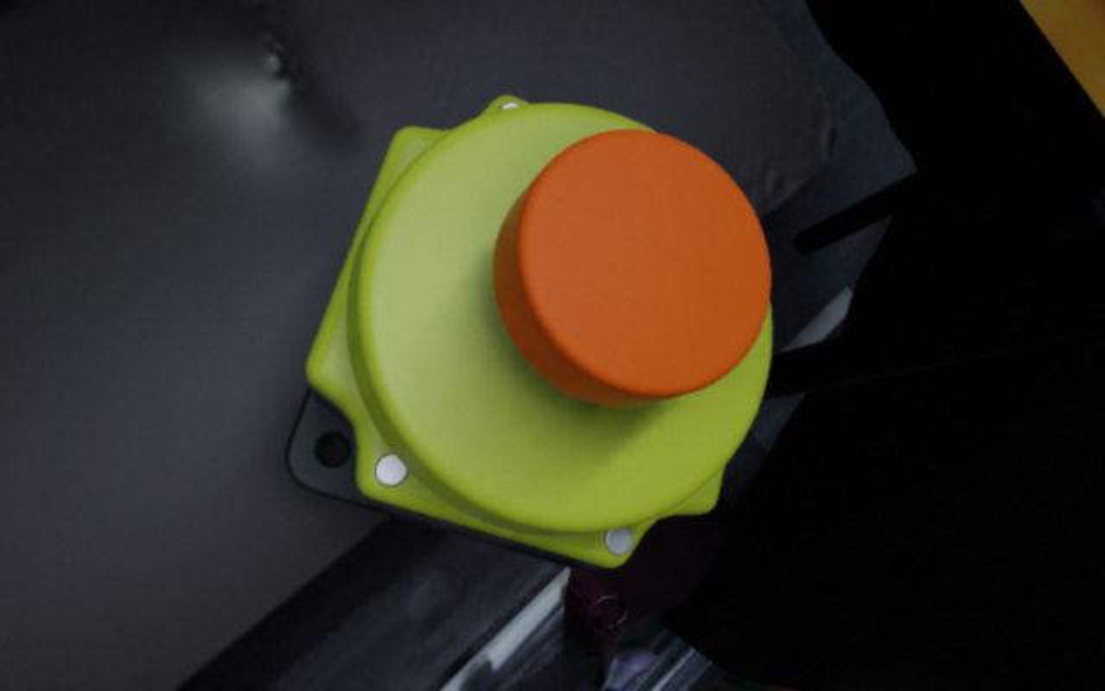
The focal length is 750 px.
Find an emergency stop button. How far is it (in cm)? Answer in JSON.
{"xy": [577, 391], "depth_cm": 10.9}
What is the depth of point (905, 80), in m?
1.312
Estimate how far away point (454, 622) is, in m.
0.988
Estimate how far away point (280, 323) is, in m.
0.177
